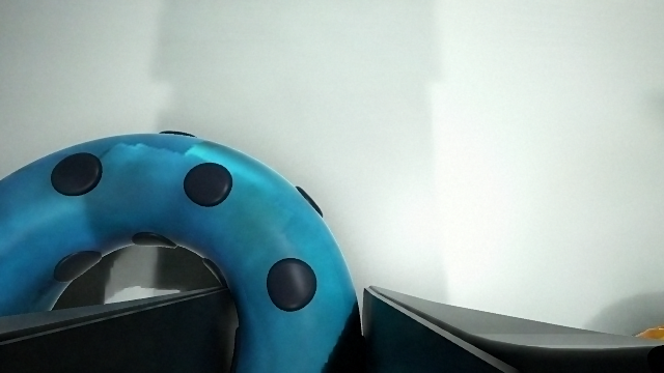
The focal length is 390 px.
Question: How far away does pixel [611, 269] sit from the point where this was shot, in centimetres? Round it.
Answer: The estimated depth of pixel [611, 269] from the camera is 12 centimetres.

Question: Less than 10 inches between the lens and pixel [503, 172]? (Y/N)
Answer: Y

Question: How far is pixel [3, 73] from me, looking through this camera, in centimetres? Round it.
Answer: Pixel [3, 73] is at a depth of 14 centimetres.

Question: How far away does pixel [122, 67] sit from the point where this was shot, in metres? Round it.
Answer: In camera coordinates, pixel [122, 67] has a depth of 0.14 metres.

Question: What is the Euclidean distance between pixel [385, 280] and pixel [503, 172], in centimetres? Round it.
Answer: As the crow flies, pixel [385, 280] to pixel [503, 172] is 5 centimetres.

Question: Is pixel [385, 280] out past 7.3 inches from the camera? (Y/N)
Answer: N

